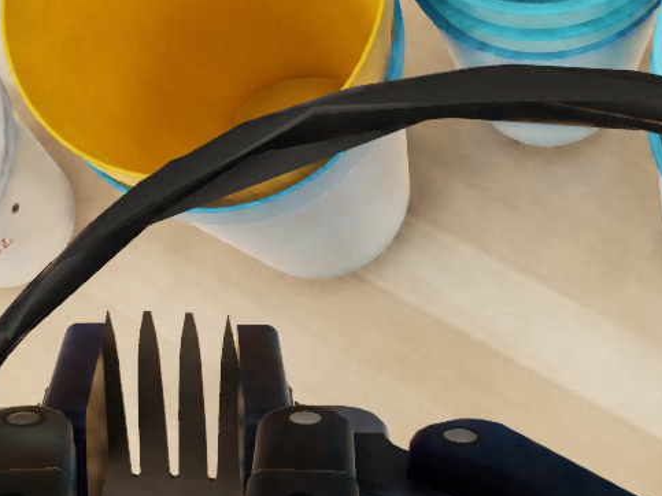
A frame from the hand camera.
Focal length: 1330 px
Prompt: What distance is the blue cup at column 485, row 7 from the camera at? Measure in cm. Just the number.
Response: 31.6

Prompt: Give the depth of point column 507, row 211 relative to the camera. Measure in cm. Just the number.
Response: 45.8

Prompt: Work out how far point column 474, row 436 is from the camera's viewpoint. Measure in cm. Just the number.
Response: 16.2

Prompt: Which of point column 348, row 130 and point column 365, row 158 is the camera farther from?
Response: point column 365, row 158

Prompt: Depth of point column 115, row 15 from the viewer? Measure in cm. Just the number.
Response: 35.9

